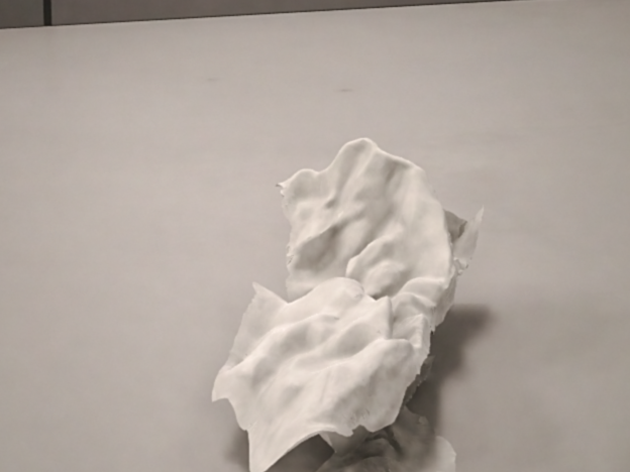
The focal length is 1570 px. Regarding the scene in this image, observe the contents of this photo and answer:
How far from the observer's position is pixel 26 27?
2.020ft

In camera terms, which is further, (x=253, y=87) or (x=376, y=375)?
(x=253, y=87)

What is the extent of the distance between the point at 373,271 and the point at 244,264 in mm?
62

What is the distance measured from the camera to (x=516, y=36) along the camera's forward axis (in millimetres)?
603

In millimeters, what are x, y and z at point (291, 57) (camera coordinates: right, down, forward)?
(-9, -65, 570)

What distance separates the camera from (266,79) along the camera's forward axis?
1.778 ft

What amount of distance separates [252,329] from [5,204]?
135 millimetres

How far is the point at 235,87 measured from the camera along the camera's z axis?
53.2cm

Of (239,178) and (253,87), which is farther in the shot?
(253,87)

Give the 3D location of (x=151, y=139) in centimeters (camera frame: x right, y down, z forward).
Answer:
(-4.9, -2.9, 47.4)

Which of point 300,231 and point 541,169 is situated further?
point 541,169

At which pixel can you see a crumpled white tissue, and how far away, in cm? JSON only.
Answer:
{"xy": [349, 301], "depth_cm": 29.5}

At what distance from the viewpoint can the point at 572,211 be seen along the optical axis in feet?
1.36

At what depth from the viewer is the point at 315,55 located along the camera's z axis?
0.57 meters

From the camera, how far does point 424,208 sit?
0.32m

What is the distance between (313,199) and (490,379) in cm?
5.7

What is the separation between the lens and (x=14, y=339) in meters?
0.34

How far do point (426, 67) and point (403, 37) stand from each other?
1.80 inches
